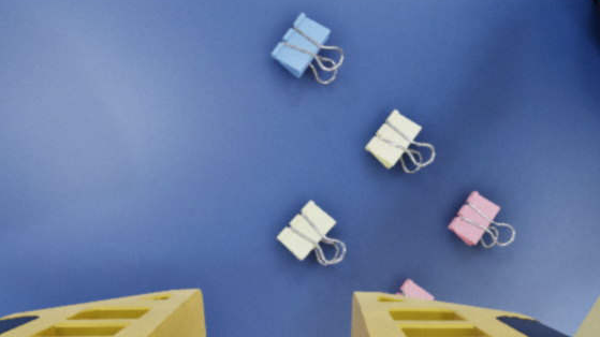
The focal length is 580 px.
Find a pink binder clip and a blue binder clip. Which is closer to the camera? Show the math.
Pink binder clip: pixel (476, 213), depth ≈ 18.5 cm
Blue binder clip: pixel (301, 41), depth ≈ 15.8 cm
Compare the depths: 15.8 < 18.5
Closer: blue binder clip
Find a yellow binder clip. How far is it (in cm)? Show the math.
Pixel: (303, 237)
Edges: (294, 218), (339, 260)
Span in the image = √((339 - 294)² + (260 - 218)²) = 62 px
Physical span ≈ 1.8 cm
Distance = focal length × physical span / span in the image = 580 × 1.8 / 62 = 16.8 cm
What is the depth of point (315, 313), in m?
0.174
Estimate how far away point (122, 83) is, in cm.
14.7
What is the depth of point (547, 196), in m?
0.201
